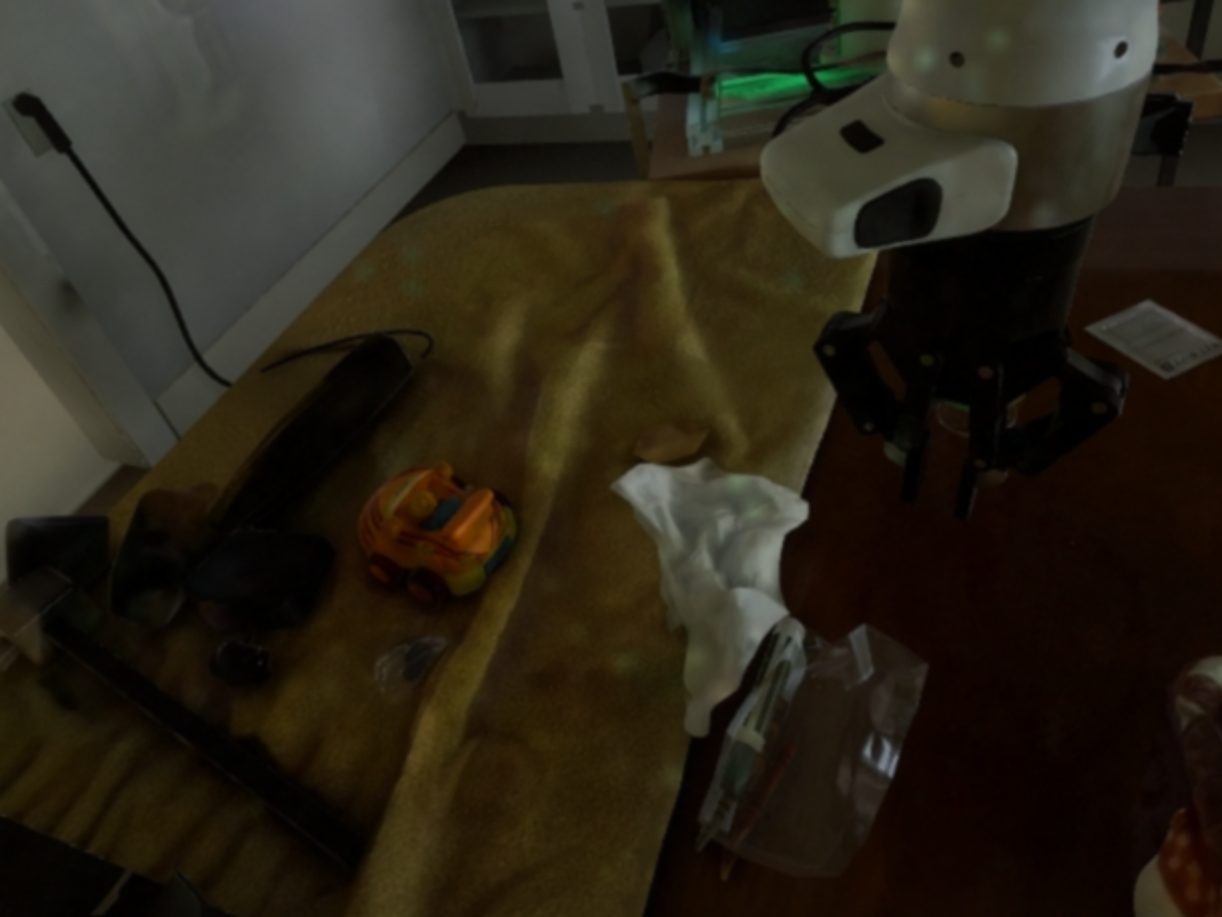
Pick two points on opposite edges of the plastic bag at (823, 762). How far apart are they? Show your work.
True size ≈ 9.1 cm
Edges: (726, 728), (888, 786)
Size in pixels = √((888 - 726)² + (786 - 728)²) = 172 px
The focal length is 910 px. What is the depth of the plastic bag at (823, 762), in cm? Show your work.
Depth = focal length × true size / size in pixels = 910 × 9.1 / 172 = 48.1 cm
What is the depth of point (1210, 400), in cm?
65.3
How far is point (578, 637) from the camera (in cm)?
60.9
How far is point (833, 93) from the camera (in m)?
0.43
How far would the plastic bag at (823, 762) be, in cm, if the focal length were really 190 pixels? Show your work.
Depth = focal length × true size / size in pixels = 190 × 9.1 / 172 = 10.1 cm
